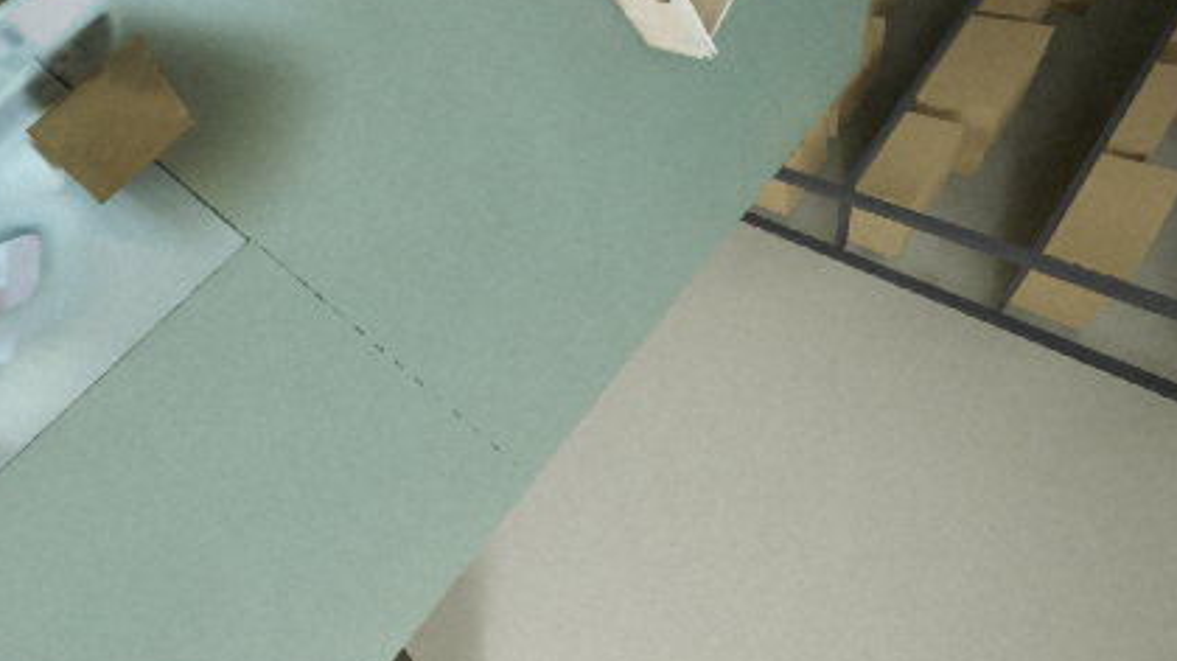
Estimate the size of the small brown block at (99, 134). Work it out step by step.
Actual size ≈ 5.9 cm
Opposite edges: (62, 167), (166, 78)
Apparent size = sqrt((166 - 62)^2 + (167 - 78)^2) = 137 px
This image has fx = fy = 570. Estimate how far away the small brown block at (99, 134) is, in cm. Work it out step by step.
Distance = focal length * actual size / apparent size = 570 * 5.9 / 137 = 24.5 cm
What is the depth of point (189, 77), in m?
0.28
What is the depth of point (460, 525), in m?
0.66
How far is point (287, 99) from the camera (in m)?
0.31
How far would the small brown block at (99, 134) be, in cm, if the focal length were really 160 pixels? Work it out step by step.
Distance = focal length * actual size / apparent size = 160 * 5.9 / 137 = 6.9 cm
